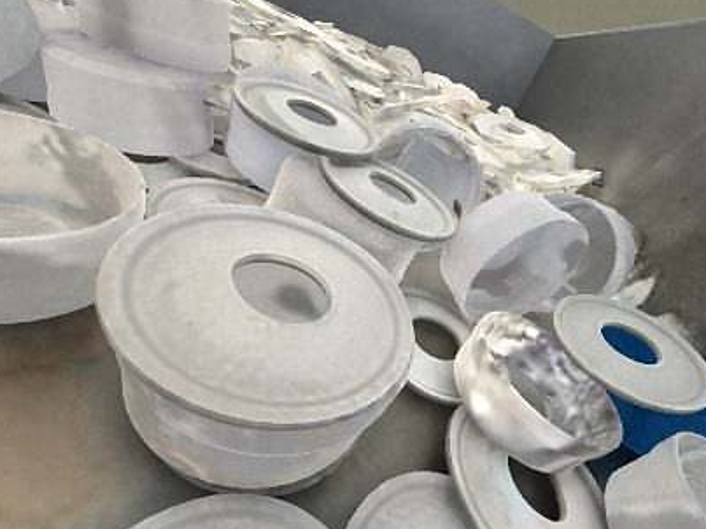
Am I right that the spot at x=531, y=148 is closer to the camera than the spot at x=181, y=263, or not?
Answer: No
Verify: the spot at x=63, y=286 has smaller depth from the camera than the spot at x=666, y=186.
Answer: Yes
What distance separates the spot at x=628, y=41 from the camera (inches)? Round it.
Answer: 14 inches
Please verify whether the lens is less than 2 inches from the spot at x=368, y=377.
Answer: No
